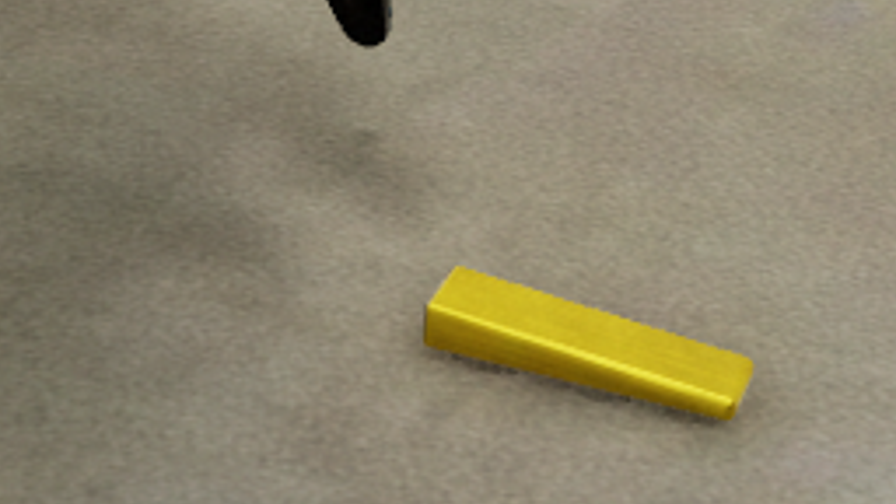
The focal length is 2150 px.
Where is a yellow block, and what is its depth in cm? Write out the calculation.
Position in the image: (694, 386)
Opposite edges: (427, 302), (748, 383)
Apparent span = √((748 − 427)² + (383 − 302)²) = 331 px
Physical span ≈ 6.6 cm
Distance from the camera = focal length × physical span ÷ apparent span = 2150 × 6.6 ÷ 331 = 42.9 cm
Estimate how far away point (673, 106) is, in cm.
53.3
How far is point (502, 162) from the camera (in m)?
0.502
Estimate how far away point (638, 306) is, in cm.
45.8
